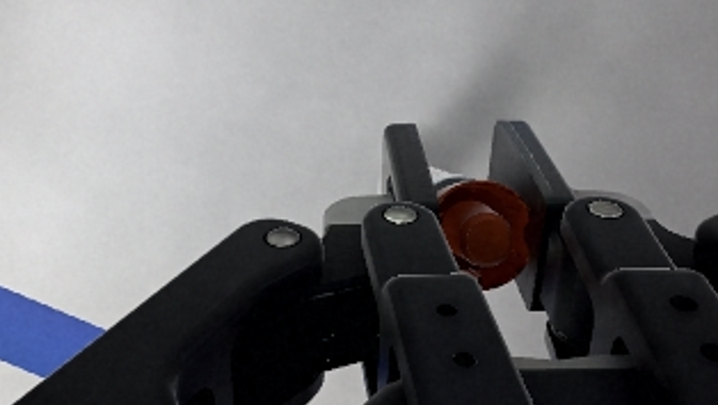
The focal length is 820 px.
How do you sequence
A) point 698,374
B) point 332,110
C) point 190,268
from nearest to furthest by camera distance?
point 698,374 < point 190,268 < point 332,110

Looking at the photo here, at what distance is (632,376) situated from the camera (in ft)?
0.321

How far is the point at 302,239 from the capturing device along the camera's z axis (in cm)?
11.9

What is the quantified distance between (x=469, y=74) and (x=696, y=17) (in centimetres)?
7.5

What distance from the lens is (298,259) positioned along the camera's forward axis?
11.5 centimetres

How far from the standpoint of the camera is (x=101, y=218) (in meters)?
0.263

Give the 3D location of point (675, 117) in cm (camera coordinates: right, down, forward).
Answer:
(10.3, -2.8, 27.1)

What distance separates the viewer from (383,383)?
0.110m

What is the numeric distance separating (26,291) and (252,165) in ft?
0.281

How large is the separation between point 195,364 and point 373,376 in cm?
3.7

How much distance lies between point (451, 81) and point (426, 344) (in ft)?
0.597

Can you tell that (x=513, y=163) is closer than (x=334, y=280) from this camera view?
No

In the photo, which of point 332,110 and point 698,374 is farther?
point 332,110

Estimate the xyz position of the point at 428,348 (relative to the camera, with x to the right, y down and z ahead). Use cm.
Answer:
(0.8, 1.6, 9.1)

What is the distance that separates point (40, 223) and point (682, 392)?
22.3cm

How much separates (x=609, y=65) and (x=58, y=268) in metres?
0.191

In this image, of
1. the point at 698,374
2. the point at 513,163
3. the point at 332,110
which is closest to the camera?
the point at 698,374

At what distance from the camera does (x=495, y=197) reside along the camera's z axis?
0.153 m

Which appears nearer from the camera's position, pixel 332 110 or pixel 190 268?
pixel 190 268

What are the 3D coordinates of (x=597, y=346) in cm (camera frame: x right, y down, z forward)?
(3.2, 1.9, 11.1)

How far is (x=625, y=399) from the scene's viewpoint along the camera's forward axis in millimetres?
94

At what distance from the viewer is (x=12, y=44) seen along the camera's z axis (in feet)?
0.826

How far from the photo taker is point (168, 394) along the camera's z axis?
0.295 ft
